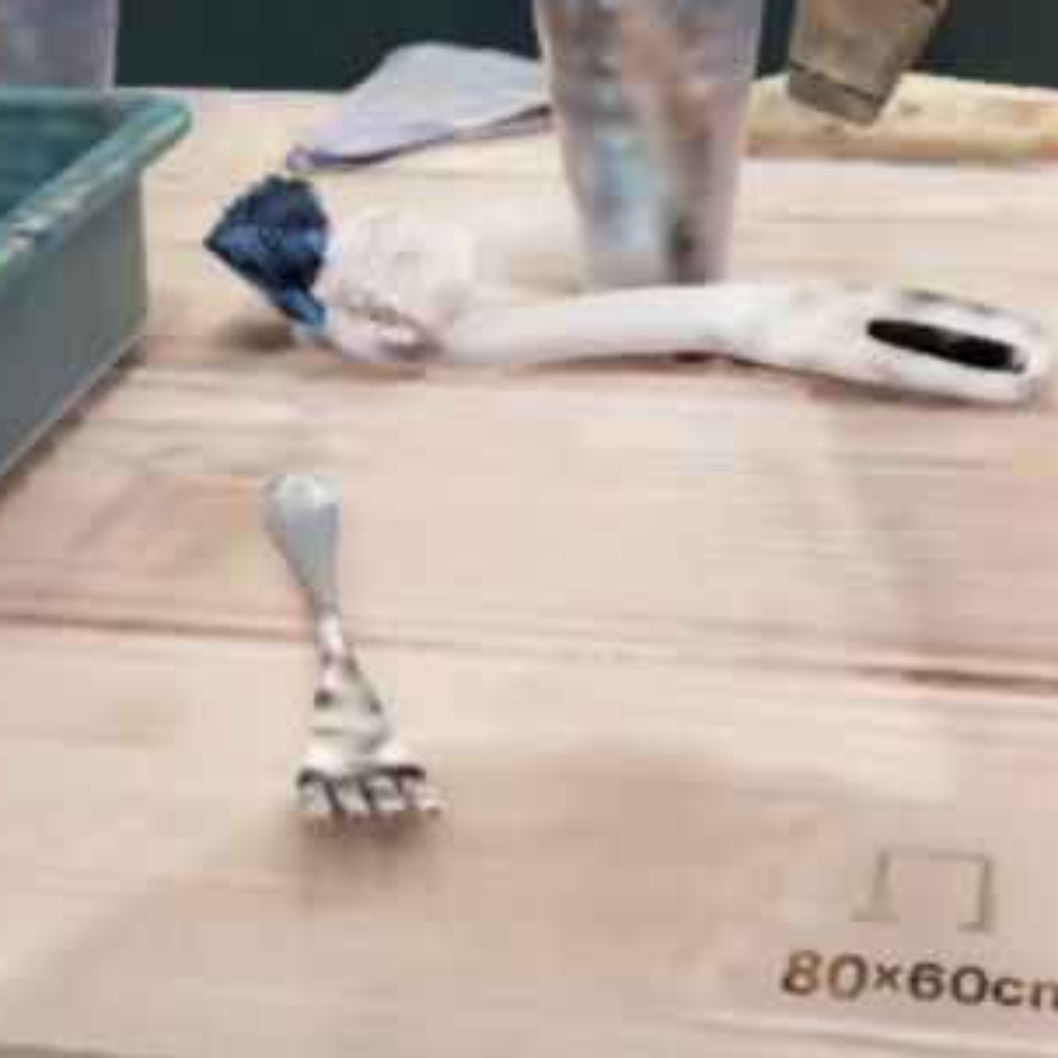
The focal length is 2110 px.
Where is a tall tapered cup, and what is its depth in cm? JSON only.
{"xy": [616, 50], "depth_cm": 62.5}
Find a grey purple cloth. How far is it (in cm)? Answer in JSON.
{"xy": [368, 123], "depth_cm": 84.1}
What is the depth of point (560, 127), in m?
0.658
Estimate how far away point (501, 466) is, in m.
0.591
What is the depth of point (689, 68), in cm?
63.0
